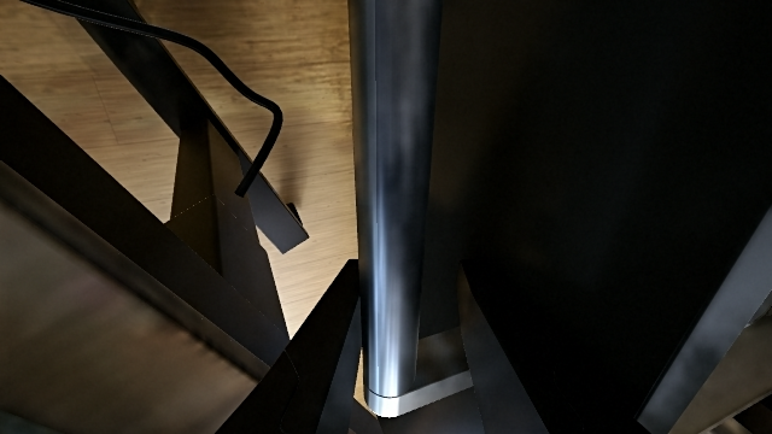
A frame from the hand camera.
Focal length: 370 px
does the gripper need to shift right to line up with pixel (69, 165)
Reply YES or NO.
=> NO.
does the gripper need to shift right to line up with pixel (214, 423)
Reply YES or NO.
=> NO.
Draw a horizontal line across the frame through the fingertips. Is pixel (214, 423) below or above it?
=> Pixel (214, 423) appears below the fingertips in the frame.
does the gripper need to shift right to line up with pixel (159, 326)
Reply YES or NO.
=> NO.
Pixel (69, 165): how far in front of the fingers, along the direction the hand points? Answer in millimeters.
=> I'd say 71 millimeters.
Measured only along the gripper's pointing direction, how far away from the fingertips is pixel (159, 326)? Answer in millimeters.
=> Roughly 24 millimeters ahead of the tips.
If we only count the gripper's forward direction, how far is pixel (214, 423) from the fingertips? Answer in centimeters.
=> It's 1.9 centimeters.
